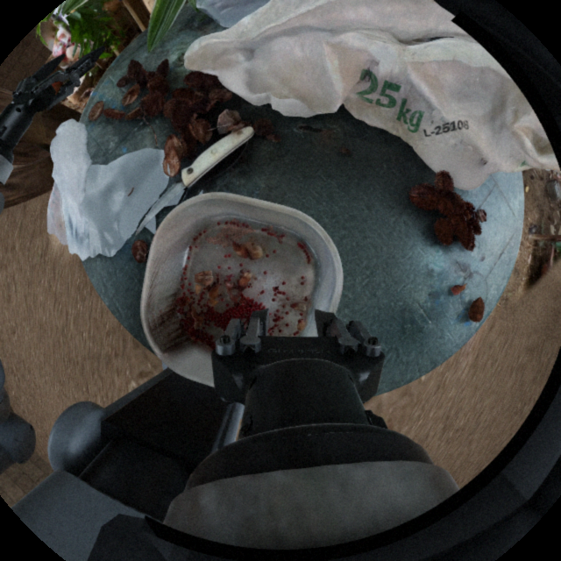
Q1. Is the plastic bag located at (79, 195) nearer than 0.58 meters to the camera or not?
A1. Yes

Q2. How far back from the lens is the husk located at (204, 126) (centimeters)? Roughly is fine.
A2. 29 centimeters

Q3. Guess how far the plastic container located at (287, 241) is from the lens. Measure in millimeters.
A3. 314 millimeters

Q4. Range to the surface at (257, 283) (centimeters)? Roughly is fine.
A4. 32 centimeters

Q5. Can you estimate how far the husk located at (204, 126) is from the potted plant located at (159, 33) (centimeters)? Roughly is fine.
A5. 28 centimeters

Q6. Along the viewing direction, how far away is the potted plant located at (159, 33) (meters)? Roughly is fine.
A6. 0.25 meters

